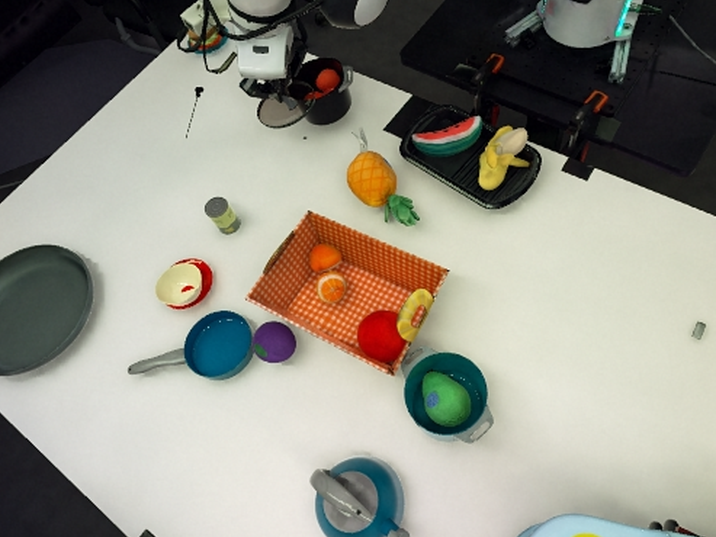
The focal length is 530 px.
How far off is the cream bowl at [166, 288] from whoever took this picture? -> 95.0 centimeters.
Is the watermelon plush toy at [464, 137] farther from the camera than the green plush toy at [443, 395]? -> Yep.
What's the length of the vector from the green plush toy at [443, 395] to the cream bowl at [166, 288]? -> 52.2 centimeters.
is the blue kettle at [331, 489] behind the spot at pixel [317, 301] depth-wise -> Nope.
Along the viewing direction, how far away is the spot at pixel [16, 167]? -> 228.6 centimeters.
